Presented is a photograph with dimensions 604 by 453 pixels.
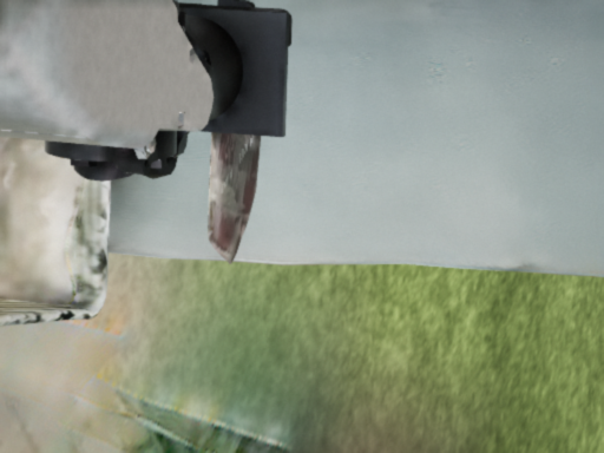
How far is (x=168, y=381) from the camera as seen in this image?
101.01 inches

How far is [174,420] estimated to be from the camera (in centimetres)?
258.5

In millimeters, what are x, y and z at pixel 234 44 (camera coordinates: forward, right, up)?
(932, -35, 95)

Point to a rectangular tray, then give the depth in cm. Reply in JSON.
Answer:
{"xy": [94, 250], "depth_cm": 120.4}

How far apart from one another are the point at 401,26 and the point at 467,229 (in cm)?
14.7

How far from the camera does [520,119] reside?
3.930ft

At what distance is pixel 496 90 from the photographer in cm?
119.9

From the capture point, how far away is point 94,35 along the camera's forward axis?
2.317 ft

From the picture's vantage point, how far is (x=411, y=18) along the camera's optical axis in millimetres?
1210

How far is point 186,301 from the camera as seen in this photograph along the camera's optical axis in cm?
261.0

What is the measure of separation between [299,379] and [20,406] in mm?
823

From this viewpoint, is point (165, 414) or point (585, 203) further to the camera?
point (165, 414)

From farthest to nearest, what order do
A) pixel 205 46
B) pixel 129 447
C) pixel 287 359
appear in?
pixel 287 359
pixel 129 447
pixel 205 46

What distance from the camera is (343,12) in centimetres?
123.0

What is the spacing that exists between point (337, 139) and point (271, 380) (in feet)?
5.397

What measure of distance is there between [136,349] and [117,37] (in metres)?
1.780

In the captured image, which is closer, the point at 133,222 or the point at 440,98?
the point at 440,98

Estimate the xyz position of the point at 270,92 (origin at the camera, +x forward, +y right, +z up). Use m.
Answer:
(0.936, -0.016, 0.070)
